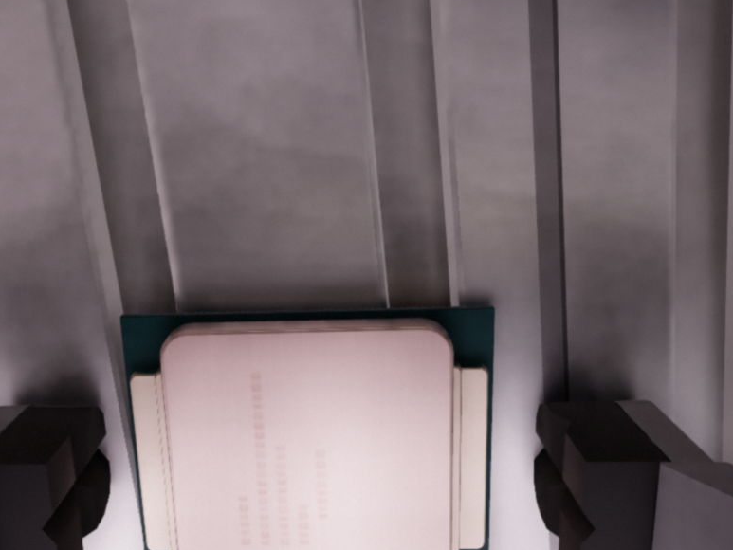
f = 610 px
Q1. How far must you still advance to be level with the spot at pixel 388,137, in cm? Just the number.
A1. 0.7

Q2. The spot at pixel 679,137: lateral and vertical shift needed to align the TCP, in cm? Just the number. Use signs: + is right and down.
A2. (5.2, -4.5)

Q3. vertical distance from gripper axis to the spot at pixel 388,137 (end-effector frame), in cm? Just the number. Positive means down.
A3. -4.5

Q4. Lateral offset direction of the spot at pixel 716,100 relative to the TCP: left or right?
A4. right

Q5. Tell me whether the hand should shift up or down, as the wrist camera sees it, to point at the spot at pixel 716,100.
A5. up

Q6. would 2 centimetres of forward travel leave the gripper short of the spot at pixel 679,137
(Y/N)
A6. N

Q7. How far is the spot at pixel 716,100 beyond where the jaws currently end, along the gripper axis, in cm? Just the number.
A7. 0.7

